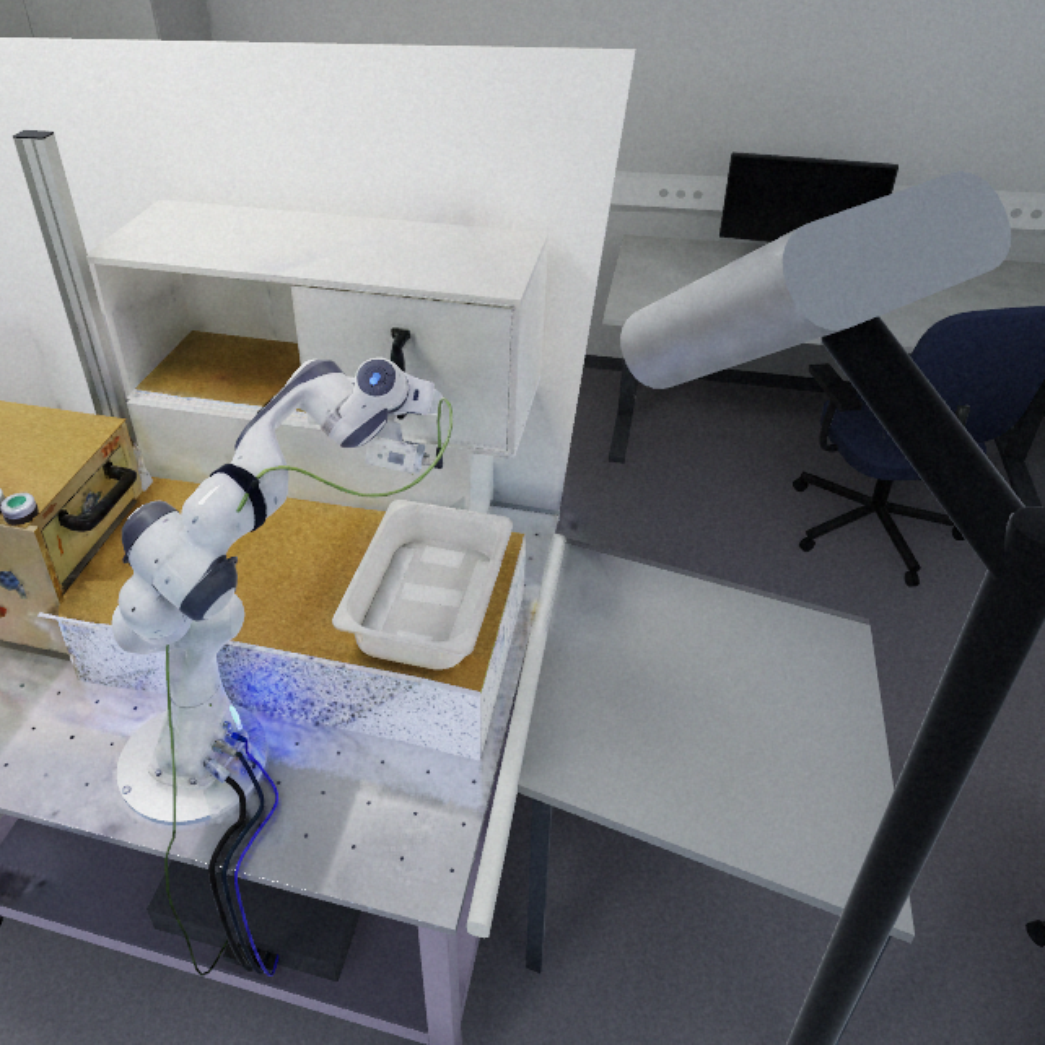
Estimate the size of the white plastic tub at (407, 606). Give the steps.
Physical span ≈ 29.3 cm
Edge pixels: (361, 561), (488, 602)
Apparent span = √((488 − 361)² + (602 − 561)²) = 133 px
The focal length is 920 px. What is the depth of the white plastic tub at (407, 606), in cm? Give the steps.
Depth = focal length × physical span / apparent span = 920 × 29.3 / 133 = 202.7 cm
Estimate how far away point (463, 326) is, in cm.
191.7
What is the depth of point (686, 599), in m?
2.252
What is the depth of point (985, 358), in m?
2.810
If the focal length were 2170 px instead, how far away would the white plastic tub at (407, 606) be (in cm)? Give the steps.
Depth = focal length × physical span / apparent span = 2170 × 29.3 / 133 = 478.1 cm
